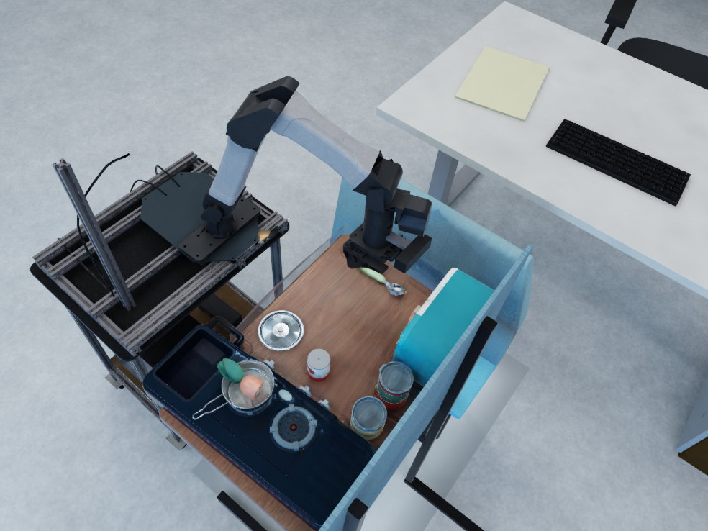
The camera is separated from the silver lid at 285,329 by 1.24 meters.
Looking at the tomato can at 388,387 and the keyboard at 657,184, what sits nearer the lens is the tomato can.
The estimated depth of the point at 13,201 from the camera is 2.27 meters.
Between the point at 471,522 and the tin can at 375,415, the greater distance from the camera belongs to the point at 471,522.
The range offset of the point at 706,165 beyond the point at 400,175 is 0.55 meters.
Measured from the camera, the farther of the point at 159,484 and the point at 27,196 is the point at 27,196.
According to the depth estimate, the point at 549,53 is 1.84 meters from the camera.
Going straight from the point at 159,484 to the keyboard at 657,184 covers 1.62 meters.
